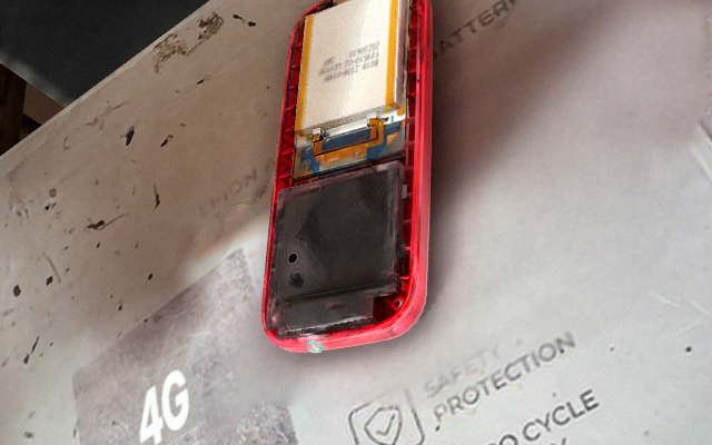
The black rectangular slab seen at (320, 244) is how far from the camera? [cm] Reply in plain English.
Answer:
From where the picture was taken, the black rectangular slab seen at (320, 244) is about 24.3 cm away.
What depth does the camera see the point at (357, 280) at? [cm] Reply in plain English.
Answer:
Looking through the camera, the point at (357, 280) is about 23.1 cm away.
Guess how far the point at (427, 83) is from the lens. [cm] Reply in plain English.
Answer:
Looking through the camera, the point at (427, 83) is about 25.5 cm away.
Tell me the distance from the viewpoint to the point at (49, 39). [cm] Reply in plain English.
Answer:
The depth at the point at (49, 39) is 54.8 cm.
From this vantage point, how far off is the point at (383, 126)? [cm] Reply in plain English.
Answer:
Measured from the camera, the point at (383, 126) is 25.5 cm away.
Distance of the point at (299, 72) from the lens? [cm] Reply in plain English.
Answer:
The point at (299, 72) sits 28.5 cm from the camera.
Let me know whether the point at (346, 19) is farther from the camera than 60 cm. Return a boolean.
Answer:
false
